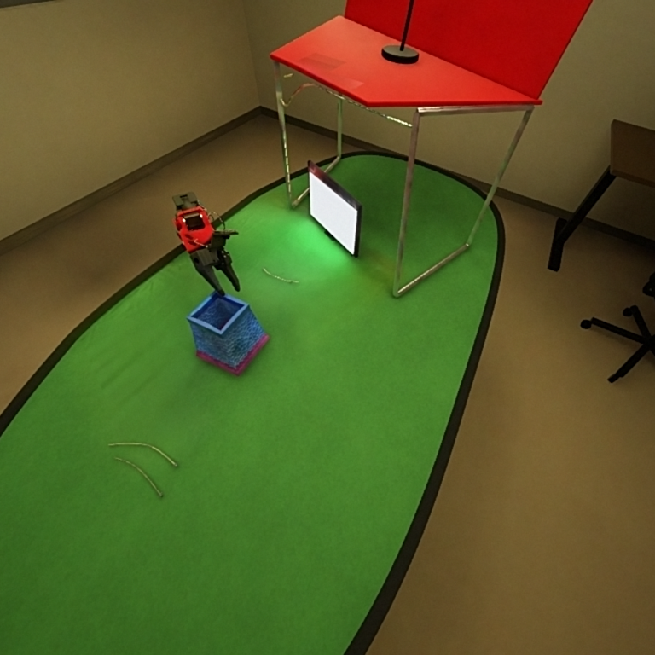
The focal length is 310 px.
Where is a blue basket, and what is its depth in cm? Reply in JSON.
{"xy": [233, 333], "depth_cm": 67.3}
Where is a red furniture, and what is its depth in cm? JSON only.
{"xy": [495, 54], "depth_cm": 76.5}
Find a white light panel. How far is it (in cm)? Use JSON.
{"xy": [340, 215], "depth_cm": 95.5}
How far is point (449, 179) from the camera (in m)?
1.360
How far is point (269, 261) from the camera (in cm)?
97.3
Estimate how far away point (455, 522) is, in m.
1.266
